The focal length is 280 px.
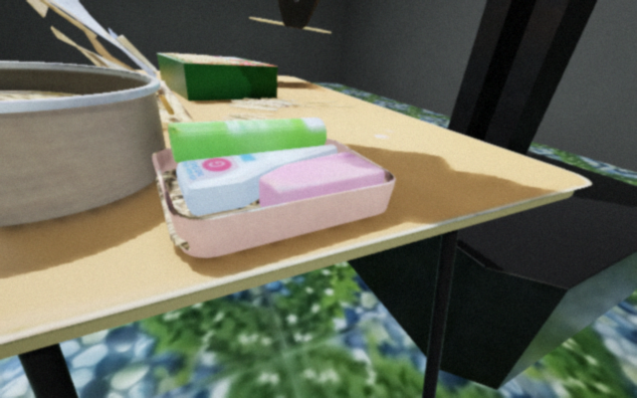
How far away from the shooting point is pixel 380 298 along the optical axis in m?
0.541

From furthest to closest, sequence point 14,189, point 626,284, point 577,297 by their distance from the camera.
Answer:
point 626,284 > point 577,297 > point 14,189

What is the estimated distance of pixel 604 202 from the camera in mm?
536

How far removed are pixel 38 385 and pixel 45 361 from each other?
0.013 m

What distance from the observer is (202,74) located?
13.06 inches

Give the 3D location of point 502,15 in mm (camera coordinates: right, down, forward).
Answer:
(339, -339, 518)

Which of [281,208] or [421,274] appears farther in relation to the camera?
[421,274]

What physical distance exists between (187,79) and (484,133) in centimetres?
62.2

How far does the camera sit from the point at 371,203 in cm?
13.4

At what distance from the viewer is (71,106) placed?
0.331 ft

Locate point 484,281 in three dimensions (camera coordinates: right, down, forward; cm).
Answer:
(20.4, 10.1, 34.6)

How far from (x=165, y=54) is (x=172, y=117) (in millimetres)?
222

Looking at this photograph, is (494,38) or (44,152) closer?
(44,152)

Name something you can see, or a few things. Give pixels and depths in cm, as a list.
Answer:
- pink tray (203, 243): 9.9 cm
- white glue bottle (198, 191): 10.8 cm
- tan irregular slab (74, 9): 24.2 cm

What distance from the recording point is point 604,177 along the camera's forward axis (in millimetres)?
664

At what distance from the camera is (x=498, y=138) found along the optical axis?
0.557m

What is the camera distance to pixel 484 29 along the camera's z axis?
0.550 metres

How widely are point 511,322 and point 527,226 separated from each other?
0.155m
